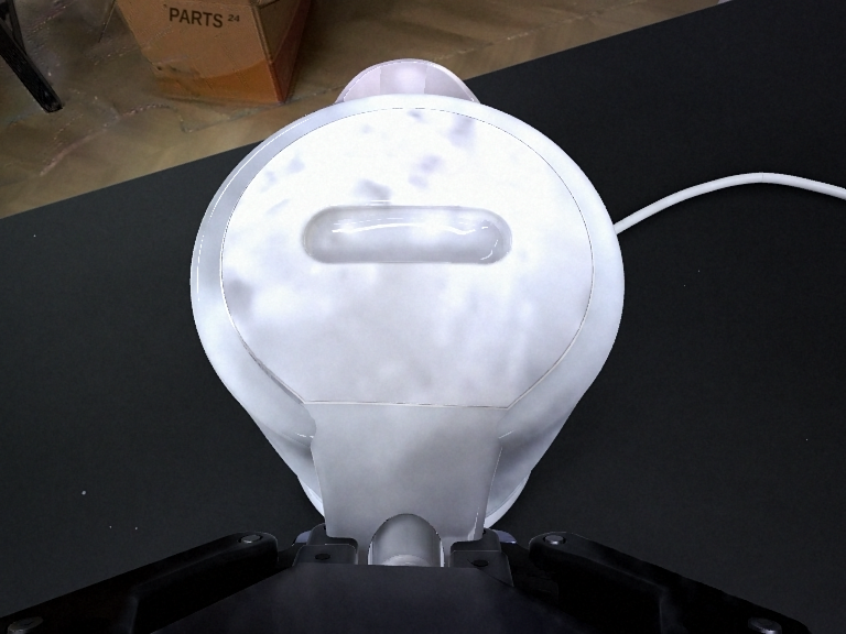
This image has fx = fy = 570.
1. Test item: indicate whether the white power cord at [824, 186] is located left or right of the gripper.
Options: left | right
right
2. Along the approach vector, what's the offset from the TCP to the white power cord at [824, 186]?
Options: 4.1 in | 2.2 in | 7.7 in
7.7 in
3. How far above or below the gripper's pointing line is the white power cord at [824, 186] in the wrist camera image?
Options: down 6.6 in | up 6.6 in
up 6.6 in
